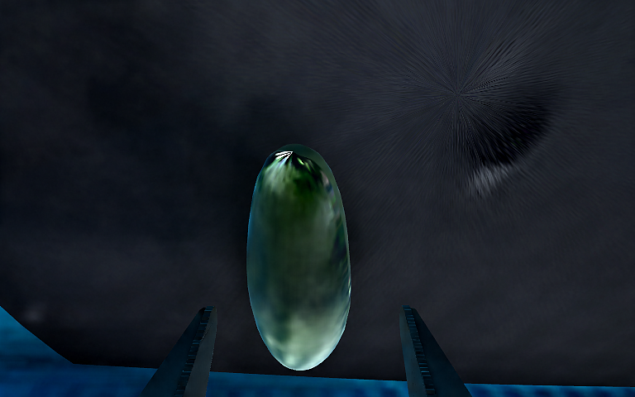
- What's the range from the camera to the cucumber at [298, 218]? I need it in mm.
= 89
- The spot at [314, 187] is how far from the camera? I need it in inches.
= 3.5
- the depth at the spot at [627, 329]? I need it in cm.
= 14.6
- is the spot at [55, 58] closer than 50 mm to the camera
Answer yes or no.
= no
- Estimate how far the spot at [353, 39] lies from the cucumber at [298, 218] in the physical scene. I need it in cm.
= 4.5
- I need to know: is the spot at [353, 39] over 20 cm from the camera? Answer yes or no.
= no
